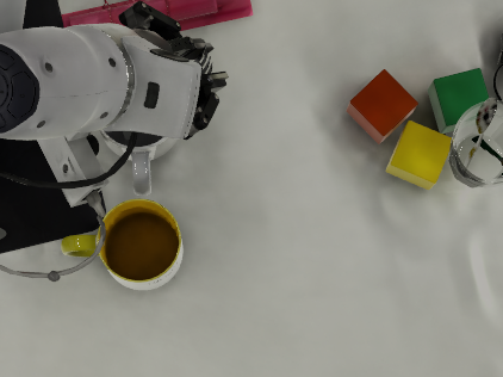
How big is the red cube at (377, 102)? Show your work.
Physical span ~ 5.3 cm
Edge pixels: (363, 88), (400, 125)
Apparent span = sqrt((400 - 363)**2 + (125 - 88)**2) = 52 px
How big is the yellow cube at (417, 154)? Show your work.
Physical span ~ 5.0 cm
Edge pixels: (396, 145), (443, 165)
Apparent span = sqrt((443 - 396)**2 + (165 - 145)**2) = 51 px
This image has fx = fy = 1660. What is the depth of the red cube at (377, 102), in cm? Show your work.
Distance = focal length * physical span / apparent span = 1660 * 5.3 / 52 = 169.2 cm
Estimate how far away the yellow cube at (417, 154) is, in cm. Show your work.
Distance = focal length * physical span / apparent span = 1660 * 5.0 / 51 = 162.7 cm
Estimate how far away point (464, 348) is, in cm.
167.6
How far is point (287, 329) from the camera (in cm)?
168.1
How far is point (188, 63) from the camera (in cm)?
133.9
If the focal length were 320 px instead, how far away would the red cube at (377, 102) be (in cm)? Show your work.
Distance = focal length * physical span / apparent span = 320 * 5.3 / 52 = 32.6 cm
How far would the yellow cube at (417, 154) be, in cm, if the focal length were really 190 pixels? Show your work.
Distance = focal length * physical span / apparent span = 190 * 5.0 / 51 = 18.6 cm
